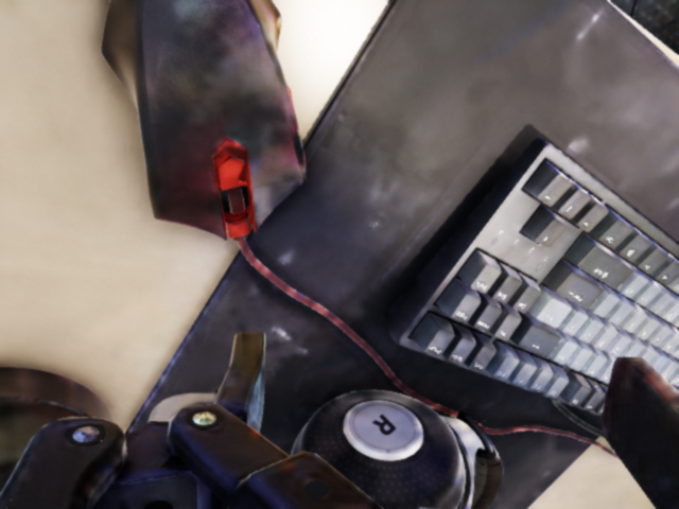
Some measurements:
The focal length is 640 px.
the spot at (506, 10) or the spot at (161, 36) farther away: The spot at (506, 10)
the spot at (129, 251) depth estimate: 29.6 cm
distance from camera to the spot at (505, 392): 47.0 cm
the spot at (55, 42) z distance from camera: 23.5 cm
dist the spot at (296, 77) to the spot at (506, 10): 10.0 cm
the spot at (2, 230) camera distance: 26.9 cm
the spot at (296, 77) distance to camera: 27.5 cm
